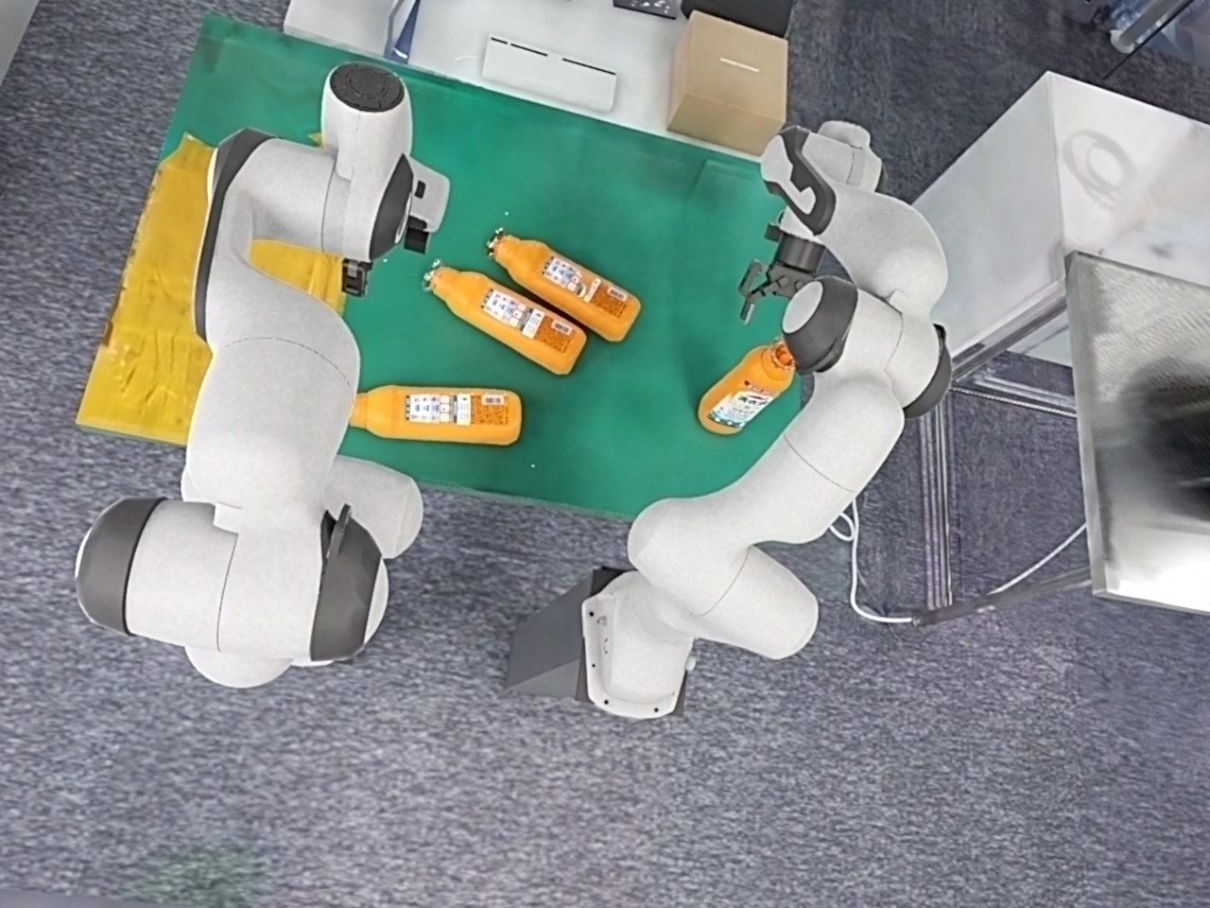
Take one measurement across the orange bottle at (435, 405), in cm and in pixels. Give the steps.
Physical size ≈ 8.5 cm
Opposite edges: (434, 439), (437, 387)
Apparent size = √((437 − 434)² + (439 − 387)²) = 52 px
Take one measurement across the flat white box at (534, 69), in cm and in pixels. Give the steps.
Physical size ≈ 26.1 cm
Opposite edges: (485, 55), (614, 92)
Apparent size = √((614 − 485)² + (92 − 55)²) = 134 px
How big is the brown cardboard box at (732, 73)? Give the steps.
Physical size ≈ 23.8 cm
Opposite edges: (713, 143), (746, 27)
Apparent size = √((746 − 713)² + (143 − 27)²) = 121 px
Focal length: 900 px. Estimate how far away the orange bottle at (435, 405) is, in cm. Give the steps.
Distance = focal length × physical size ÷ apparent size = 900 × 8.5 ÷ 52 = 147.1 cm
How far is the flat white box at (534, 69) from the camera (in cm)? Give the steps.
Distance = focal length × physical size ÷ apparent size = 900 × 26.1 ÷ 134 = 175.3 cm
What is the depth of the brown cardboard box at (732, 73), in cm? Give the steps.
Distance = focal length × physical size ÷ apparent size = 900 × 23.8 ÷ 121 = 177.0 cm
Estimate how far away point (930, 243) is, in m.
1.040
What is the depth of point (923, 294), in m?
1.038
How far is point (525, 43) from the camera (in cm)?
181.3
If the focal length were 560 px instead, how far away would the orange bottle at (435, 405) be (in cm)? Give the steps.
Distance = focal length × physical size ÷ apparent size = 560 × 8.5 ÷ 52 = 91.5 cm
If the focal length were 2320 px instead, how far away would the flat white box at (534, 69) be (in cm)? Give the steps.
Distance = focal length × physical size ÷ apparent size = 2320 × 26.1 ÷ 134 = 451.9 cm
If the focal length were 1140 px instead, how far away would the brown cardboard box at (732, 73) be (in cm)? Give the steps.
Distance = focal length × physical size ÷ apparent size = 1140 × 23.8 ÷ 121 = 224.2 cm
